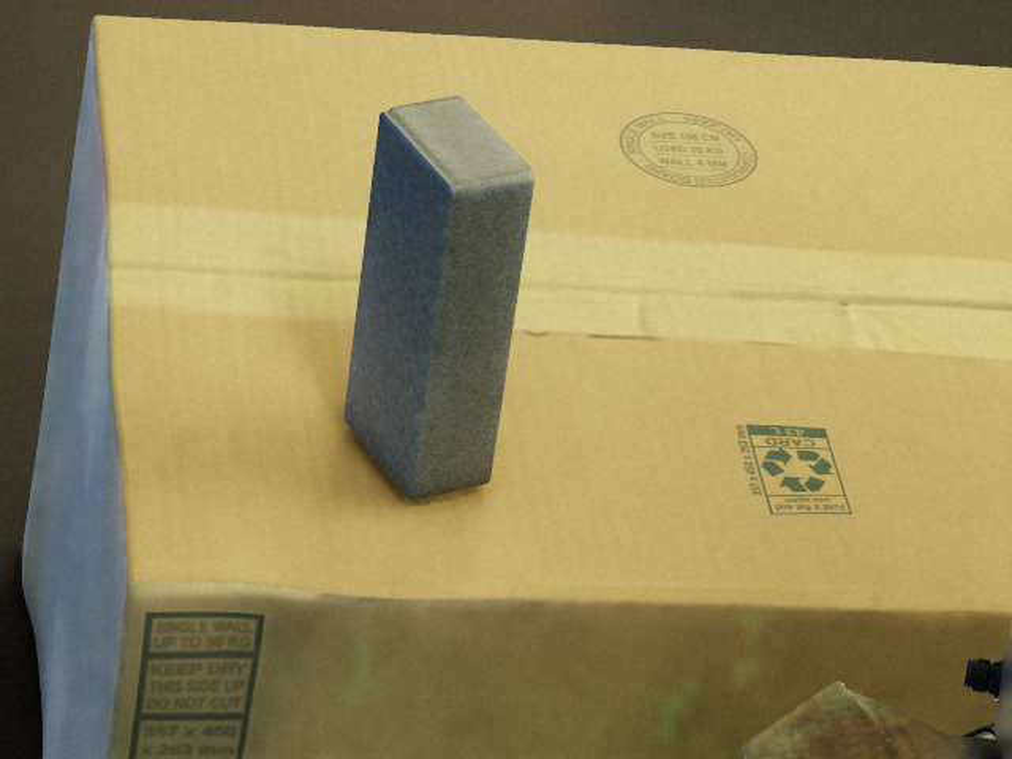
* **the rectangular block @ (404, 356) actual length:** 0.13 m
* **the rectangular block @ (404, 356) distance from viewpoint:** 1.24 m
